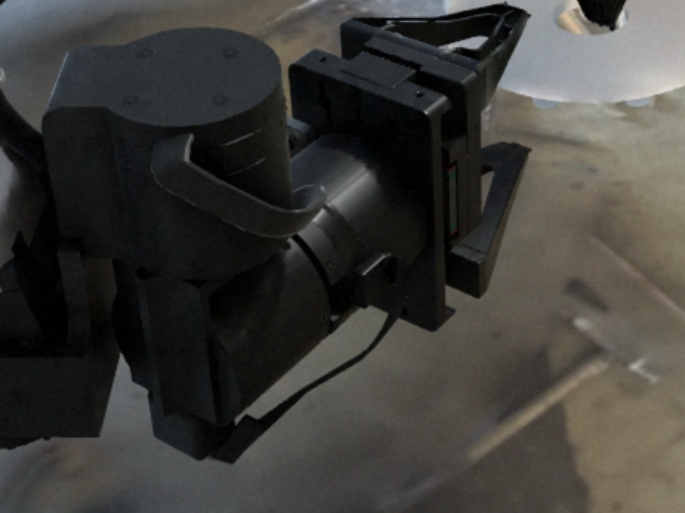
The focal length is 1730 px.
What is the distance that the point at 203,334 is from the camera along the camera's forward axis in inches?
21.65

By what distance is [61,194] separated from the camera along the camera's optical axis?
53.7cm

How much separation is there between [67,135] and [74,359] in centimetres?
7.4

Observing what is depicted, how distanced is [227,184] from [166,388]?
9.4 centimetres

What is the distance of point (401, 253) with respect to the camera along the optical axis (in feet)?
2.014

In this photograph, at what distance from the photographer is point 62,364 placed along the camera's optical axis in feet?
1.812

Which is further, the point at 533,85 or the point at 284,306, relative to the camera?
the point at 533,85

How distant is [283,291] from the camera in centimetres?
57.1

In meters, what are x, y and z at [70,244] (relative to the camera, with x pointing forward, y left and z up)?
(0.544, 0.085, 0.004)

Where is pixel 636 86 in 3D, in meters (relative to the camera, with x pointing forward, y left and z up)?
(0.669, -0.115, 0.066)

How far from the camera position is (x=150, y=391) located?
0.589 m

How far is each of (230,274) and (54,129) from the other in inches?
2.77

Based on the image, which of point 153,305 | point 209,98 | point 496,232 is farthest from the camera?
point 496,232

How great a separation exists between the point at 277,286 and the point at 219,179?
0.073 metres

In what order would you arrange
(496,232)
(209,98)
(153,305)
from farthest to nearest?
1. (496,232)
2. (153,305)
3. (209,98)

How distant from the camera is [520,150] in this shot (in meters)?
0.713

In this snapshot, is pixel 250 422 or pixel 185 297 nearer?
pixel 185 297

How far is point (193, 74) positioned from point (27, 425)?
131 mm

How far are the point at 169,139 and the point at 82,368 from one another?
8.9cm

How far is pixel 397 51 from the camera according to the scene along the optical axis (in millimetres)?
621

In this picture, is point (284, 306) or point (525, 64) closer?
point (284, 306)

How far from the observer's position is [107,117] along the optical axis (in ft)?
1.698

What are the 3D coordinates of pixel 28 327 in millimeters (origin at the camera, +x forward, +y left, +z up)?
(552, 99, -22)
